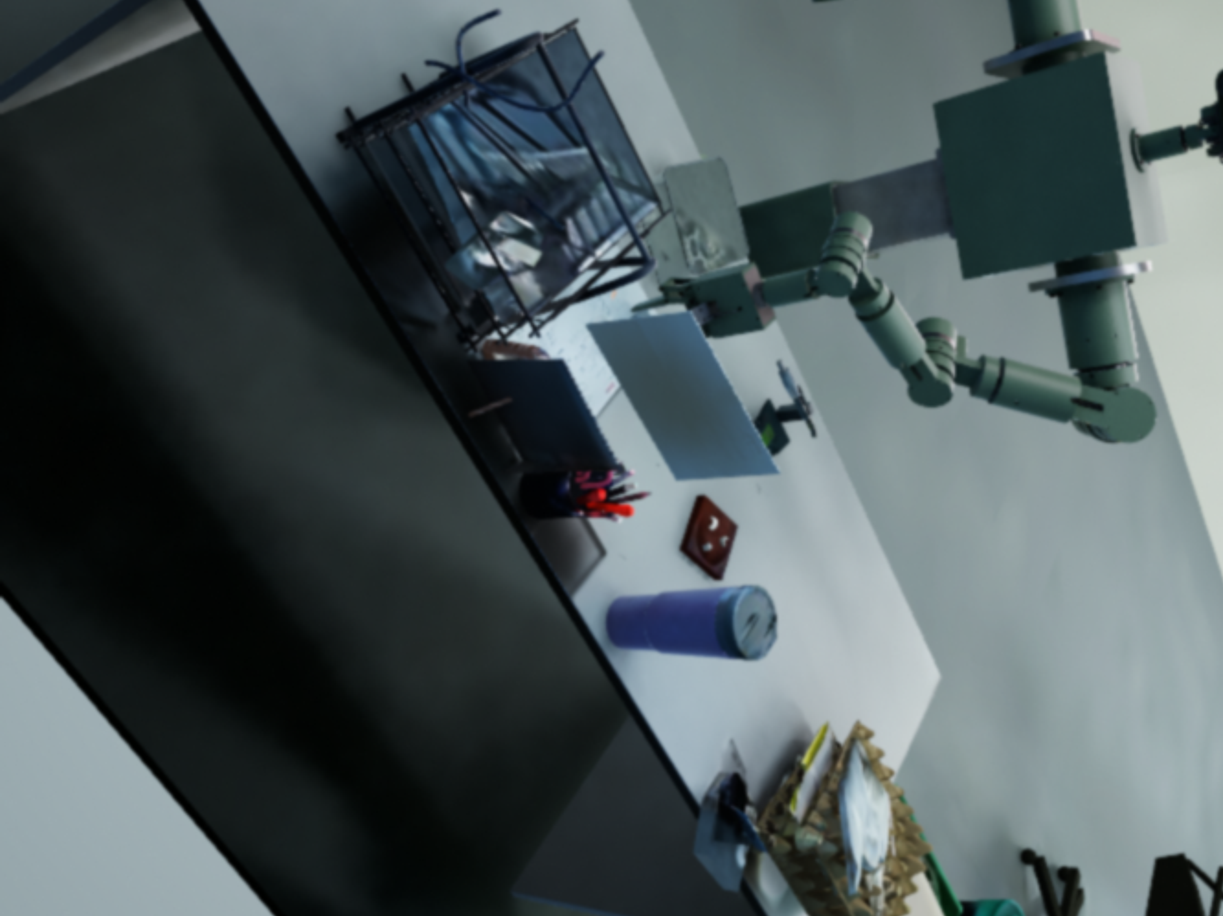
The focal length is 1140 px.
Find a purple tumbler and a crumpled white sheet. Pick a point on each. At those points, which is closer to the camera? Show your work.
Purple tumbler: pixel (693, 610), depth ≈ 155.0 cm
Crumpled white sheet: pixel (867, 843), depth ≈ 177.1 cm
Depths: 155.0 < 177.1
Closer: purple tumbler
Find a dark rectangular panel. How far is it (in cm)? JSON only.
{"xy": [549, 408], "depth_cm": 142.1}
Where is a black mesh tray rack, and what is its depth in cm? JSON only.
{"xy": [467, 182], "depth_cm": 128.8}
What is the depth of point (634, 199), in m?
1.55
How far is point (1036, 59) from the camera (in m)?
1.80
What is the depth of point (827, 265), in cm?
154.8
